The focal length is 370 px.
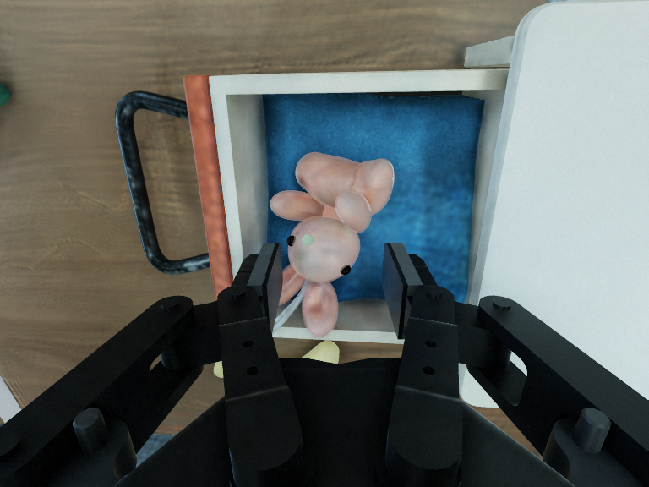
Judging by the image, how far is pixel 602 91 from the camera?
0.354 feet

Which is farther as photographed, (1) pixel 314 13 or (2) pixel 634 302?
(1) pixel 314 13

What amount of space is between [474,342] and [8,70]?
289 mm

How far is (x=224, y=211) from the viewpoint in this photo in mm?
153

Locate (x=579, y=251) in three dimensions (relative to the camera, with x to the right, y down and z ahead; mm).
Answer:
(87, 3, 128)

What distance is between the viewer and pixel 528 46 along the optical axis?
0.105 m

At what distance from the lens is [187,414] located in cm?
33.0

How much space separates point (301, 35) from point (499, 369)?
0.604 ft

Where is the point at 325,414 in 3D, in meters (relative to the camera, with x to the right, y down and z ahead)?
(0.000, 0.035, 0.076)

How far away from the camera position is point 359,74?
0.127m

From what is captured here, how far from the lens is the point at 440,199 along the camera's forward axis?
17.4cm

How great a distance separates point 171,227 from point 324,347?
0.134 meters

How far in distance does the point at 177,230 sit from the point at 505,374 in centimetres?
21.6

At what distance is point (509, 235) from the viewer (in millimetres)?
128

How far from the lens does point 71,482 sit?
0.070 metres

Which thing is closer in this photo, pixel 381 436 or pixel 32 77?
pixel 381 436

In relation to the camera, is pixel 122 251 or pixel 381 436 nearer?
pixel 381 436
